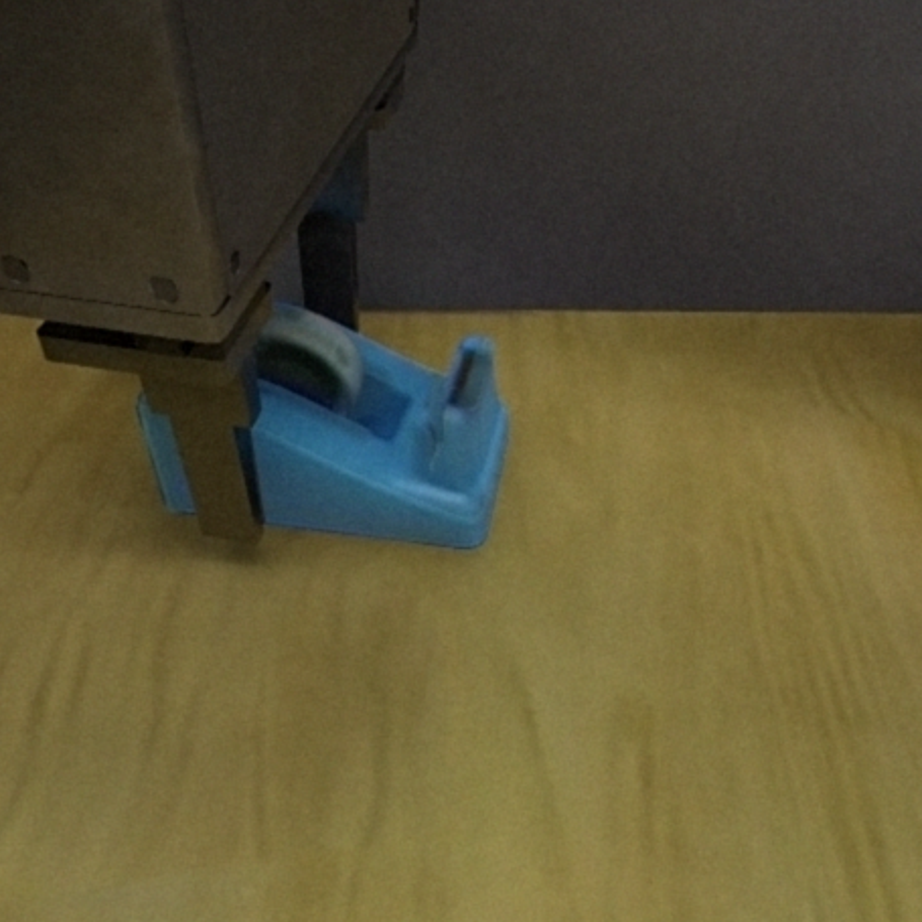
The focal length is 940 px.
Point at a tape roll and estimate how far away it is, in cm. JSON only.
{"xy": [290, 355], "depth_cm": 24.9}
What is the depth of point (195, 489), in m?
0.230
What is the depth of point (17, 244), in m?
0.156
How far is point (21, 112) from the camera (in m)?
0.140
